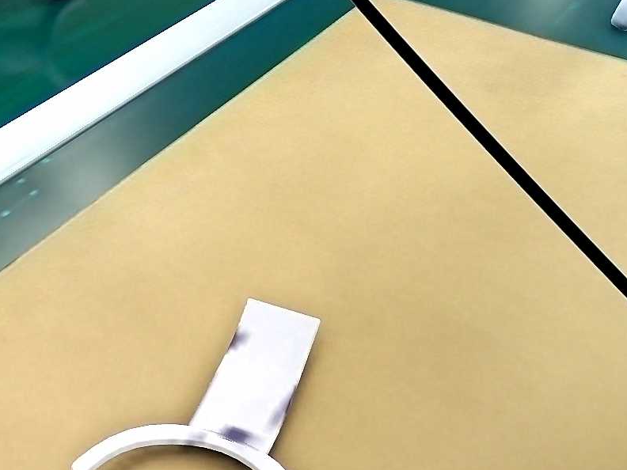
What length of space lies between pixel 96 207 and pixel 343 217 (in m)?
0.109

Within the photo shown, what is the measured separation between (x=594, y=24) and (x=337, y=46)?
0.157 meters

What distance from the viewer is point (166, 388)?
0.261 m

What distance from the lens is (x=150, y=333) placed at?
28.0 cm

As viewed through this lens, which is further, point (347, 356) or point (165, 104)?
point (165, 104)

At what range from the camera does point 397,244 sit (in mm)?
319

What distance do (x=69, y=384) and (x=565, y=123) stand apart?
26.6 centimetres

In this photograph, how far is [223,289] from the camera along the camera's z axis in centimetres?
29.7

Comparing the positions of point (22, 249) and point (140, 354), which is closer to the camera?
point (140, 354)

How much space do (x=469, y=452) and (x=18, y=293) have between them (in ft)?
0.587

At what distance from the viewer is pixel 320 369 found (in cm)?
26.9

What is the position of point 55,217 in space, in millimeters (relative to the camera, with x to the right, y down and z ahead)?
(-115, -8, 332)

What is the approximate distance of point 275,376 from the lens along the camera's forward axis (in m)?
0.255

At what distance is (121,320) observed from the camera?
11.19 inches

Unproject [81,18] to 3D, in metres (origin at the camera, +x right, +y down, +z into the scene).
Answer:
(-0.151, -0.141, 0.489)

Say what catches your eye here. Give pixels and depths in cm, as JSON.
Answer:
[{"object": "white curved-end strip", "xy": [247, 376], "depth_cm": 25.5}]

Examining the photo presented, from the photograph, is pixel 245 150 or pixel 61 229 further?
pixel 245 150

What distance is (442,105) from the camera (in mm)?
397
